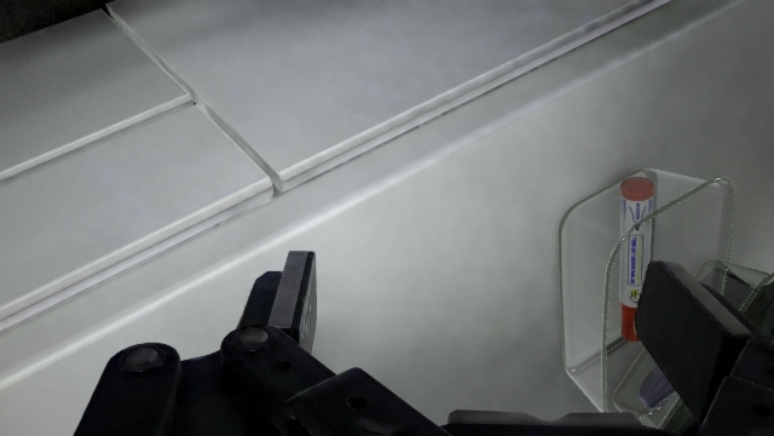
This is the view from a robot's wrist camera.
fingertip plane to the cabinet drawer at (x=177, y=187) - 19 cm
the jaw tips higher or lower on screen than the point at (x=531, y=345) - higher
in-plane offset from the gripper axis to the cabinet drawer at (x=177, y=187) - 14 cm left, 4 cm down
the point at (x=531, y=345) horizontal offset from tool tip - 8 cm right
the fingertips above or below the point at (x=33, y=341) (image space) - above
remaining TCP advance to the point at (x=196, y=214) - 15 cm
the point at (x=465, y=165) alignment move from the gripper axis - 2 cm right, 2 cm down
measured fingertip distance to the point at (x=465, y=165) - 16 cm
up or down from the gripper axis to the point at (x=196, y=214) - down
